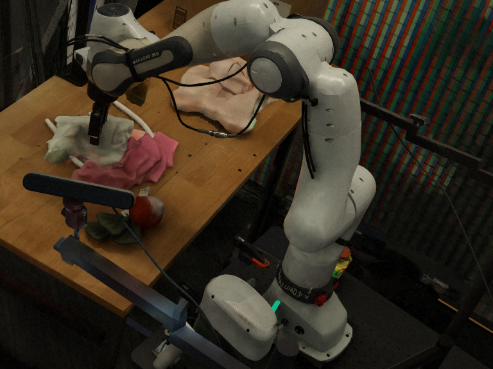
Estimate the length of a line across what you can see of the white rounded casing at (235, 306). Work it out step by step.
Actual size ≈ 18.4 cm
Opposite edges: (216, 277), (266, 353)
Size in the image = √((266 − 216)² + (353 − 277)²) = 91 px
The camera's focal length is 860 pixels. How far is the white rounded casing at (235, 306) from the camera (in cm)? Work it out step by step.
Depth = focal length × actual size ÷ size in the image = 860 × 18.4 ÷ 91 = 173.9 cm
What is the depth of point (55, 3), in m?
3.202
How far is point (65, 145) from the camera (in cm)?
203.3
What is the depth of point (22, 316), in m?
2.768
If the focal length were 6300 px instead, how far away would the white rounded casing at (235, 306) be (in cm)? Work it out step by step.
Depth = focal length × actual size ÷ size in the image = 6300 × 18.4 ÷ 91 = 1273.8 cm
